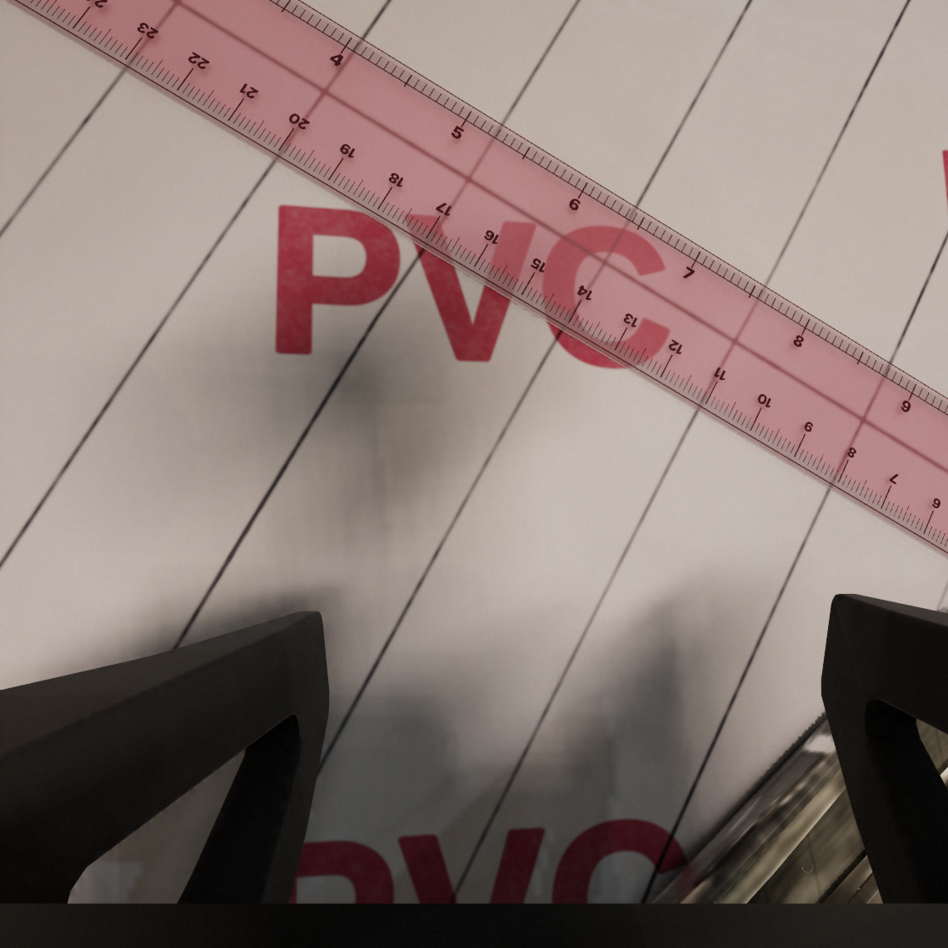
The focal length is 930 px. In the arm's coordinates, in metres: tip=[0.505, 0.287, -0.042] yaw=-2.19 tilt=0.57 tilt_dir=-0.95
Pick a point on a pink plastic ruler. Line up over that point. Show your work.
Pink plastic ruler: at (436, 157)
Going straight down, the gripper lands at: (507, 651)
Offset right in the picture ~ -0.014 m
Offset up in the picture ~ 0.091 m
Picture right, in the arm's axes = (cos(yaw), sin(yaw)) = (cos(-2.19), sin(-2.19)) = (-0.580, -0.814)
Picture up, in the arm's axes = (-sin(yaw), cos(yaw)) = (0.814, -0.580)
Move = offset right * picture right + offset up * picture up = -0.014 * (-0.580, -0.814) + 0.091 * (0.814, -0.580) = (0.082, -0.041) m
New position = tip + move = (0.505, 0.287) + (0.082, -0.041) = (0.587, 0.246) m
Length of the move = sqrt(0.082**2 + (-0.041)**2) = 0.092 m
Lined up already (within 0.02 m)? 0.092 >= 0.02, so no
